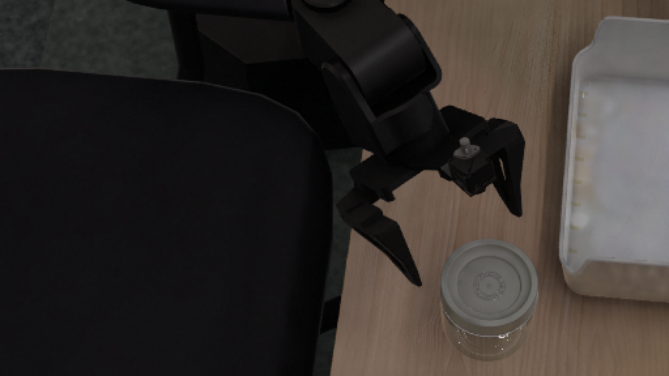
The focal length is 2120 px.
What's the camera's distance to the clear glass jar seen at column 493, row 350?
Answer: ~173cm
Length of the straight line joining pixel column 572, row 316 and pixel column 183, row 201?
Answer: ~43cm
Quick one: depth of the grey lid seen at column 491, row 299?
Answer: ~171cm
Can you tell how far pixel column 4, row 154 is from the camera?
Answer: ~206cm
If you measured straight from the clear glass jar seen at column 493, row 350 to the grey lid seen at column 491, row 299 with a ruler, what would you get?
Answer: ~5cm
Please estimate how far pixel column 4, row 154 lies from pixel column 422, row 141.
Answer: ~58cm
